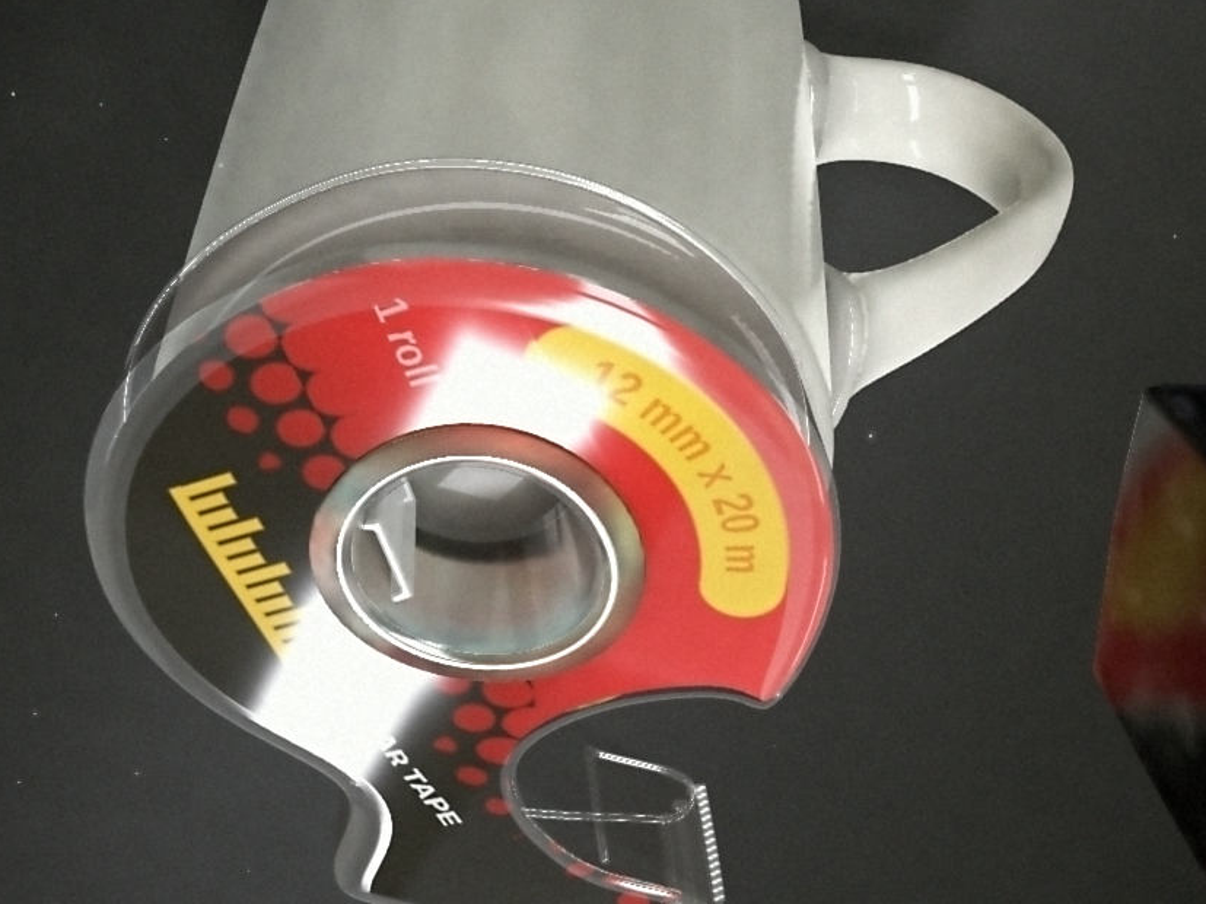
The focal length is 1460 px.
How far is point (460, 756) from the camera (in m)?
0.15
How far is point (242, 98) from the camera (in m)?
0.17
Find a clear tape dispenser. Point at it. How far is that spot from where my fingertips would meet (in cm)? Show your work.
Where the fingertips would meet: at (451, 428), depth ≈ 10.5 cm
Clear tape dispenser: at (257, 554), depth ≈ 13.2 cm
Ahead = object depth - fingertip depth = 13.2 - 10.5 = 2.7 cm
Right of the fingertips ≈ -2.0 cm
Down from the fingertips ≈ 1.3 cm
Straight-line distance = √(ahead² + right² + down²) = √(2.7² + (-2.0)² + 1.3²) = 3.6 cm
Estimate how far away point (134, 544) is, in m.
0.13
